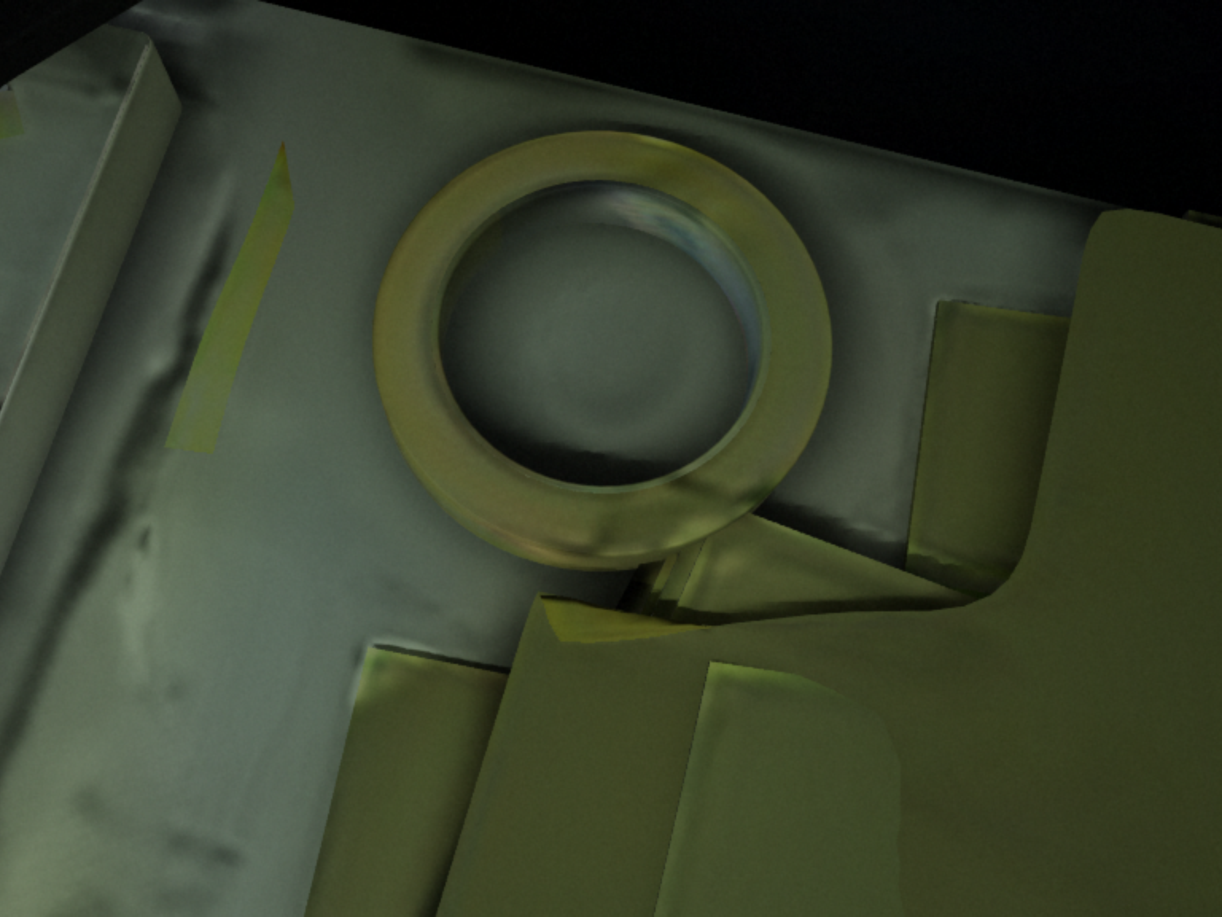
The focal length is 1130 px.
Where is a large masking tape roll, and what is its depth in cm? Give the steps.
Pixel: (630, 166)
Edge pixels: (399, 450), (801, 241)
Span in pixels = √((801 - 399)² + (450 - 241)²) = 453 px
Physical span ≈ 10.8 cm
Distance = focal length × physical span / span in pixels = 1130 × 10.8 / 453 = 26.9 cm
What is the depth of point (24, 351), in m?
0.260
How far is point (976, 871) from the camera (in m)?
0.227
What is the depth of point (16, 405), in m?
0.261
